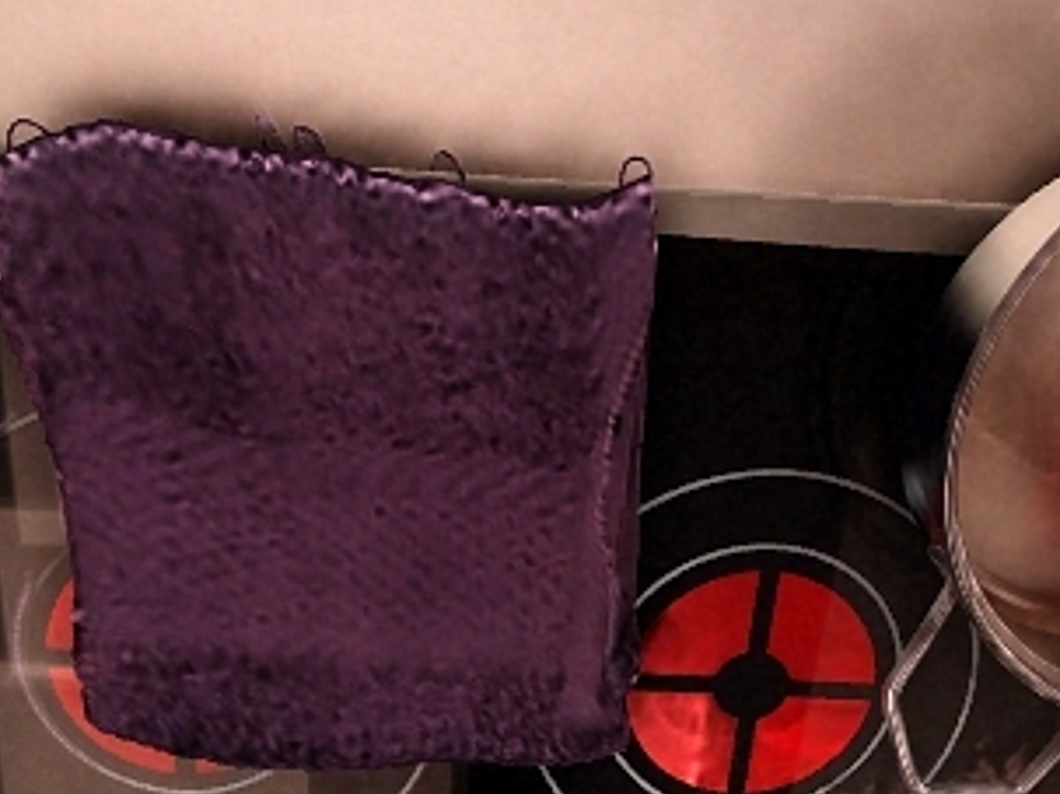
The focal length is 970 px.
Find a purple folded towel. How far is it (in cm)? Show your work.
Location: (432, 522)
Edge pixels: (321, 146), (321, 773)
Span in pixels = 773 - 146 = 627 px
Actual span ≈ 11.0 cm
Depth = focal length · actual span / span in pixels = 970 · 11.0 / 627 = 17.0 cm
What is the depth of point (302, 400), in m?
0.16
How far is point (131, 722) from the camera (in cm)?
18.2
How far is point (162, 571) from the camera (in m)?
0.17
